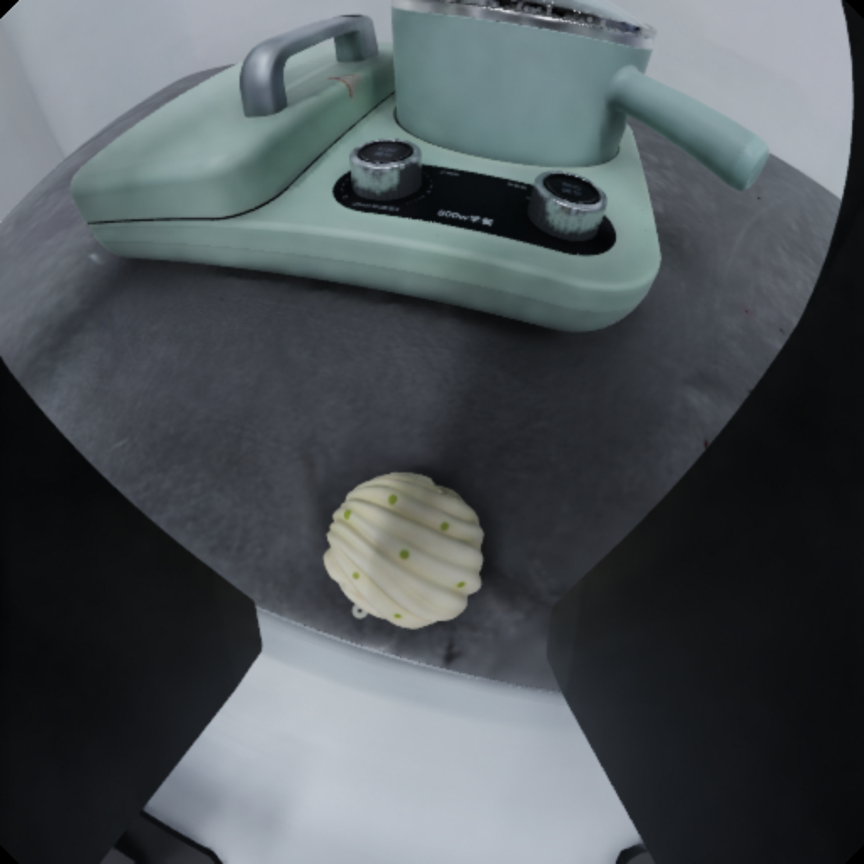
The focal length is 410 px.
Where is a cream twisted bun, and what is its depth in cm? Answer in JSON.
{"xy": [422, 532], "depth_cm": 12.4}
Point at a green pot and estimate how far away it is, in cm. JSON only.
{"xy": [483, 105], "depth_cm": 16.0}
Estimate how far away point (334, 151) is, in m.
0.191
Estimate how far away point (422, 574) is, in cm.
12.1
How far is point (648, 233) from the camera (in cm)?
16.5
